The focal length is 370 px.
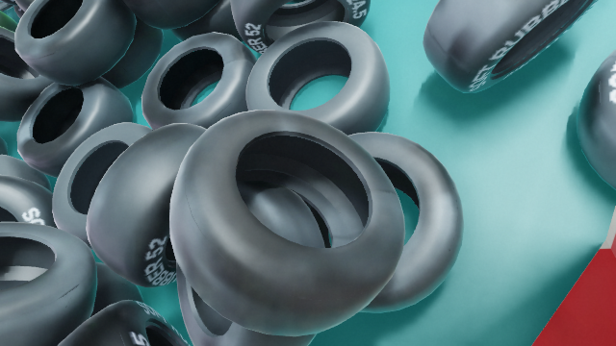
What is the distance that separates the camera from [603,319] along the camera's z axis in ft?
0.245

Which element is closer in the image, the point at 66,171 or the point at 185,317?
the point at 185,317

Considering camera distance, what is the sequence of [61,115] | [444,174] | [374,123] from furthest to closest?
1. [61,115]
2. [374,123]
3. [444,174]

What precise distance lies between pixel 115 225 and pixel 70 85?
102 mm

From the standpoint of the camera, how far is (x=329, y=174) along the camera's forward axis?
0.101 m

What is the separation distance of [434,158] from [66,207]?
0.415 ft

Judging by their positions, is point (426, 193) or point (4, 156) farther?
point (4, 156)

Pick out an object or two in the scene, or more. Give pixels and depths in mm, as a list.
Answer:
- dark grey tire (210,199): 64 mm

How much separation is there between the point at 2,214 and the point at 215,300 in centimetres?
13.4

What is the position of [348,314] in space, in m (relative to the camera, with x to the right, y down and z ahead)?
(0.008, 0.026, 0.069)

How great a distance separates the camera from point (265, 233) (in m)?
0.063

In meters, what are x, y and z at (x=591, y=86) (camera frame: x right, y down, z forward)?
(0.073, -0.022, 0.095)

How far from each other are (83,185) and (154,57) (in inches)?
2.84

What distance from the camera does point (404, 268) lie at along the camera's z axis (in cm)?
8.7

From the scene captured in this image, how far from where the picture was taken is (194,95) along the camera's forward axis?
0.165 meters

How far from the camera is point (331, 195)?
101 mm

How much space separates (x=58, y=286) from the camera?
0.091m

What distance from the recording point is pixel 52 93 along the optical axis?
16.8cm
